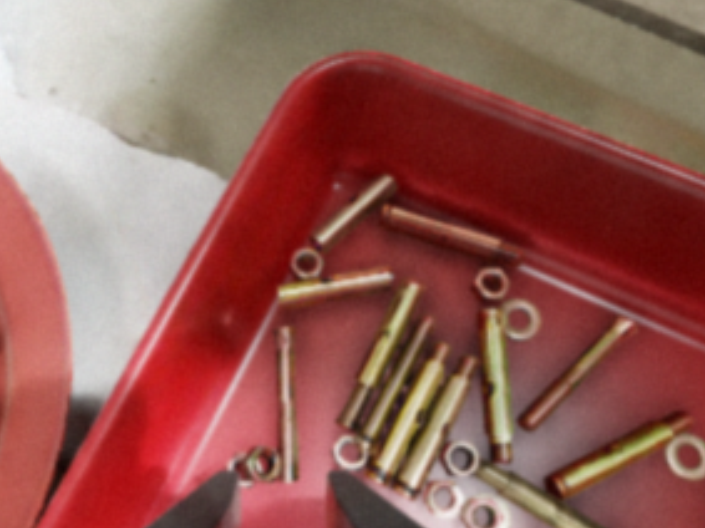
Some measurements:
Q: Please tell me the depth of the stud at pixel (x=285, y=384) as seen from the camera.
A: 0.173 m
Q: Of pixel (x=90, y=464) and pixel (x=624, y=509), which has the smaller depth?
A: Pixel (x=90, y=464)
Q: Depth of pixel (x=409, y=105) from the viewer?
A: 0.189 m
